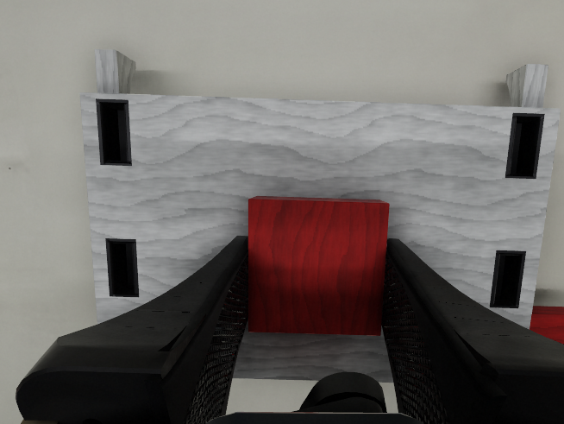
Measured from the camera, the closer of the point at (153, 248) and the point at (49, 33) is the point at (153, 248).
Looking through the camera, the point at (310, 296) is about 11.0cm away.
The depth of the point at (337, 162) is 12.1cm.
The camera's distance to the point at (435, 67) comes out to 14.7cm.
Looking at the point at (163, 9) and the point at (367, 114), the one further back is the point at (163, 9).
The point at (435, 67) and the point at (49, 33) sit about 16.6cm from each other.
